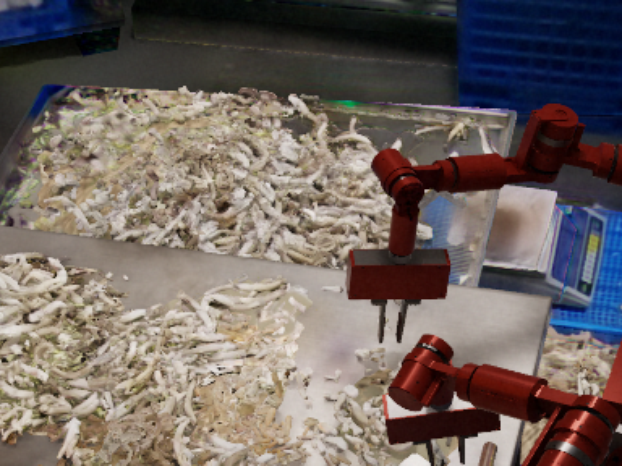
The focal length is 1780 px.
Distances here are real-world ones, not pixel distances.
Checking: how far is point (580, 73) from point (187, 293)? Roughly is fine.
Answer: 1.7 m
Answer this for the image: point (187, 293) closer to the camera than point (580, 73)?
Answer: yes
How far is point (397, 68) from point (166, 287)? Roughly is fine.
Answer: 1.8 m
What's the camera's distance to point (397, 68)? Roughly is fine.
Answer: 4.8 m
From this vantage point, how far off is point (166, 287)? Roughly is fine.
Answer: 3.2 m
